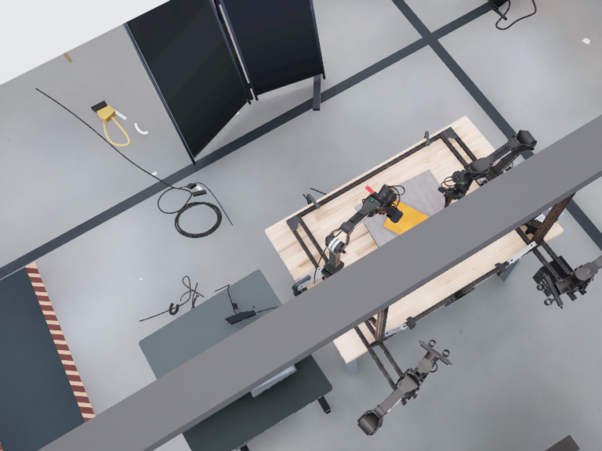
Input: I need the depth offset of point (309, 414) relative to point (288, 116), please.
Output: -0.77 m
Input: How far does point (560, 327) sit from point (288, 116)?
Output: 2.20 m
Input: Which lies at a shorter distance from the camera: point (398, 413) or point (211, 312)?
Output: point (211, 312)
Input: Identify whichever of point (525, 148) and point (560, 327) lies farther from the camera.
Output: point (560, 327)
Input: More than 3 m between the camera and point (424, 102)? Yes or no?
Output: yes
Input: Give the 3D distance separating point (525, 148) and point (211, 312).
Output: 1.59 m
